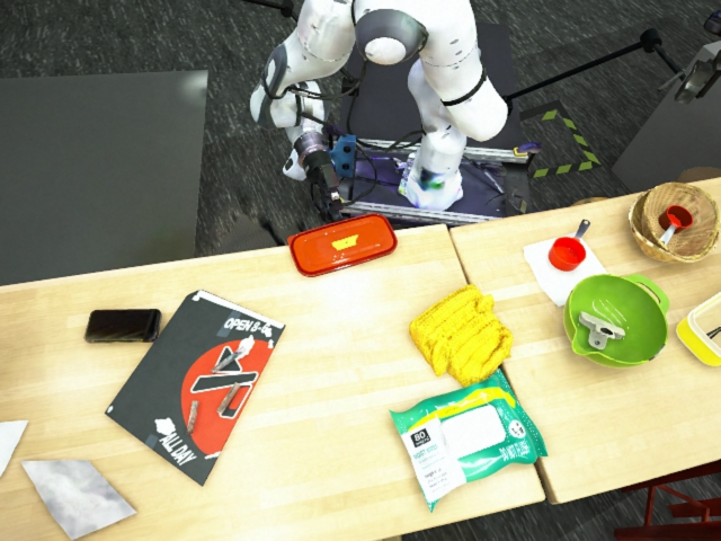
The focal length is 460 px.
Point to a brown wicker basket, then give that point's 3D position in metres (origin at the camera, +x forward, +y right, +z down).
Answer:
(705, 230), at (1.034, 0.785, -0.091)

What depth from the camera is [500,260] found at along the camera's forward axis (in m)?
1.029

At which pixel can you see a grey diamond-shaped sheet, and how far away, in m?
[90,512], 0.732 m

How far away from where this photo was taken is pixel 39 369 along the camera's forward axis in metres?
0.855

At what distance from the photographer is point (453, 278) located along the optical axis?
100.1 centimetres

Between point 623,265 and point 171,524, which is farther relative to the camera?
point 623,265

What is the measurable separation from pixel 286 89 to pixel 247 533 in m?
0.852

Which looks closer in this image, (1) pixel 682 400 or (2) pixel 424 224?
(1) pixel 682 400

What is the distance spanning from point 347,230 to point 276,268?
7.17 inches

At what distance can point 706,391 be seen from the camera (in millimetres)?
893

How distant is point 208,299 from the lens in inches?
36.99

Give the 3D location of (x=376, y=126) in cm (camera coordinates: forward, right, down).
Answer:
(149.9, 5.4, -47.3)

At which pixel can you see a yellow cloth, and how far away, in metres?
[465, 329], 0.901 metres

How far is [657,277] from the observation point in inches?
40.22

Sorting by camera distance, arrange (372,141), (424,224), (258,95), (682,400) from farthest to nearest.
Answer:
(372,141)
(424,224)
(258,95)
(682,400)

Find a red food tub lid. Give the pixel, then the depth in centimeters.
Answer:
(372, 237), 103.0 centimeters

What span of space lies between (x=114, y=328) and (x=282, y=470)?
42.9cm

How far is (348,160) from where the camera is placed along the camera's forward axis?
1161 millimetres

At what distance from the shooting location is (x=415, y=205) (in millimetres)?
1291

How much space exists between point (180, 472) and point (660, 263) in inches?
42.94

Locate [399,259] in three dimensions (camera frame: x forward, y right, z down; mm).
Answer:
(1019, 87, -24)

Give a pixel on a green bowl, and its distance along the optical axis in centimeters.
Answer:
(633, 347), 91.1 centimeters
